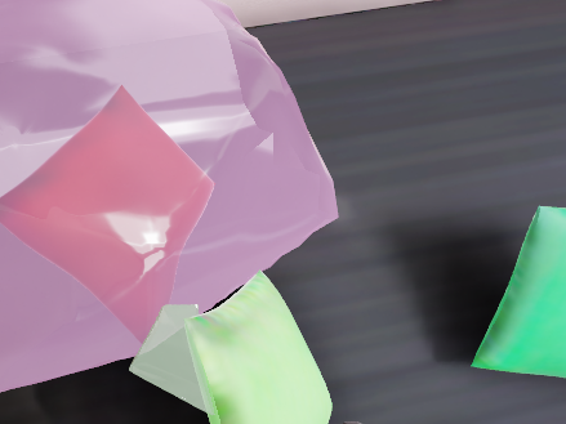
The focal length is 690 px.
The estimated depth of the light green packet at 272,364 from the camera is seventeen centimetres.
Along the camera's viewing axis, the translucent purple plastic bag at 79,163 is seventeen centimetres out.
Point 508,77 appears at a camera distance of twenty-five centimetres.
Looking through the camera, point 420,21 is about twenty-five centimetres away.
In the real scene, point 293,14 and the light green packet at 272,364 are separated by thirteen centimetres, point to point.
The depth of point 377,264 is twenty-two centimetres.
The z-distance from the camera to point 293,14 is twenty-four centimetres.
